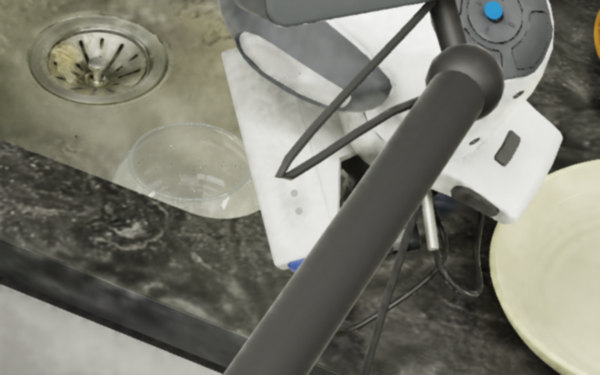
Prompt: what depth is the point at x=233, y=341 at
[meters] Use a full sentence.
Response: The camera depth at the point at x=233, y=341 is 1.51 meters.

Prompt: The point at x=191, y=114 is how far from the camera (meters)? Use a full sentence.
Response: Seen from the camera, the point at x=191, y=114 lies at a depth of 1.89 meters.

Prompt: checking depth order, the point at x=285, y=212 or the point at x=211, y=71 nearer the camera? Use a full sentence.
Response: Between the point at x=285, y=212 and the point at x=211, y=71, the lens is nearest to the point at x=285, y=212.

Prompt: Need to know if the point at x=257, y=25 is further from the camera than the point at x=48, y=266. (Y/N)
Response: N

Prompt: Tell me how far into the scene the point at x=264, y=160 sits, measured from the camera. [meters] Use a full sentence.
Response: Seen from the camera, the point at x=264, y=160 lies at a depth of 1.35 meters.

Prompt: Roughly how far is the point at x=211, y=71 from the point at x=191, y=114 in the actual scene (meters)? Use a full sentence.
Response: The 3D distance between the point at x=211, y=71 and the point at x=191, y=114 comes to 0.06 meters.

